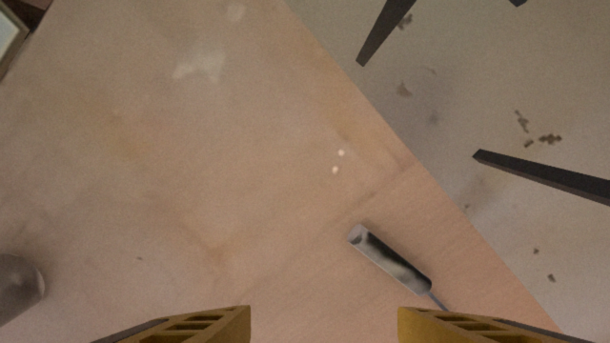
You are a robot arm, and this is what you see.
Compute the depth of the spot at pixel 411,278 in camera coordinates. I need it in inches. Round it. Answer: 12 inches.
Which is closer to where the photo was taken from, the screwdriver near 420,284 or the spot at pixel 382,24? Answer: The screwdriver near 420,284.
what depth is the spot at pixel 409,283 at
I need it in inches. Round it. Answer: 12 inches.
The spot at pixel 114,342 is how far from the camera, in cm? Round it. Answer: 6 centimetres.
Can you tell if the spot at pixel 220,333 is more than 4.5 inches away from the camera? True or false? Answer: False.
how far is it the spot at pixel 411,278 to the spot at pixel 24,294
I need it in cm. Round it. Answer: 54 centimetres.
